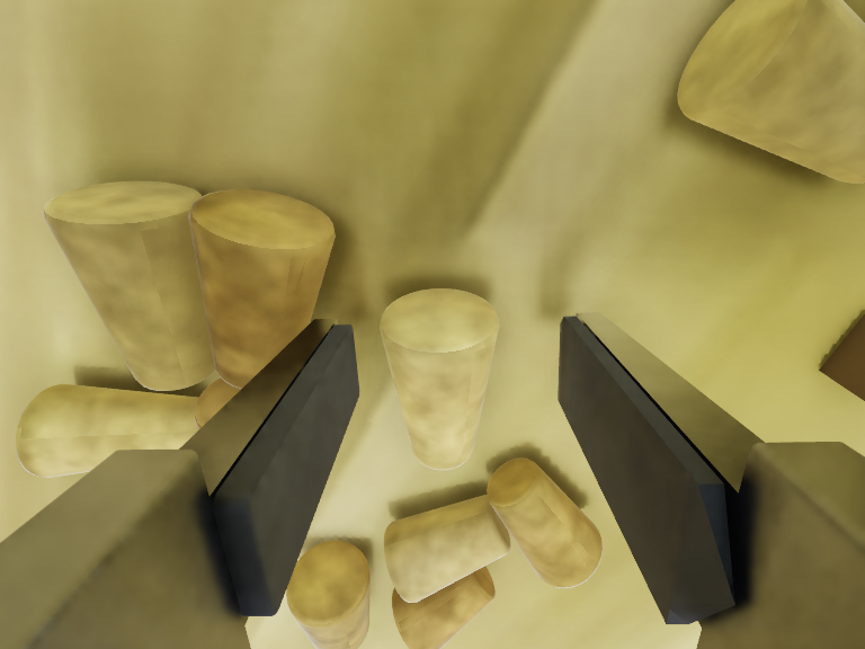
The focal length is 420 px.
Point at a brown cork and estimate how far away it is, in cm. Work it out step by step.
Location: (522, 508)
Opposite edges: (515, 541), (574, 502)
Size in pixels = sqrt((574 - 515)^2 + (541 - 502)^2) = 71 px
True size ≈ 1.8 cm
Depth = focal length * true size / size in pixels = 420 * 1.8 / 71 = 10.6 cm
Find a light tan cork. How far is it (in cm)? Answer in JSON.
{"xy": [451, 398], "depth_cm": 7.9}
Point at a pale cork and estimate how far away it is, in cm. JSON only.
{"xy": [437, 554], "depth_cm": 10.8}
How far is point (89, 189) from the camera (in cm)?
7.3
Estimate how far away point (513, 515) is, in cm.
10.2
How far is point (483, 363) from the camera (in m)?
0.078
